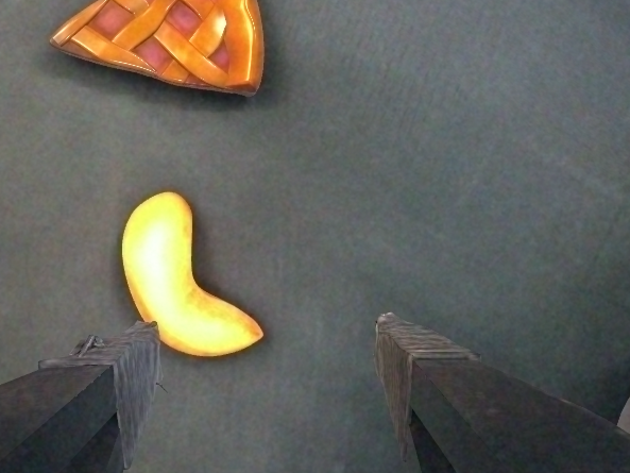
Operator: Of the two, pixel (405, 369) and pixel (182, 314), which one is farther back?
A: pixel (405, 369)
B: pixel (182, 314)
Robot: B
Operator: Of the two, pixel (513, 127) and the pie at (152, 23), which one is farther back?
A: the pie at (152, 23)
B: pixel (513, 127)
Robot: B
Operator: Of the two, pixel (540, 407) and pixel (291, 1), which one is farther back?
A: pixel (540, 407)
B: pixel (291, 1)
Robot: B
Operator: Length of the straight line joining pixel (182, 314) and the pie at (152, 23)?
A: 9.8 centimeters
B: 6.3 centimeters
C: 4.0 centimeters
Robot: A
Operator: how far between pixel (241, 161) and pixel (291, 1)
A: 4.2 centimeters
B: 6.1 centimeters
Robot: B
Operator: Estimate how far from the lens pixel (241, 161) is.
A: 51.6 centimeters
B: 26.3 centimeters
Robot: B
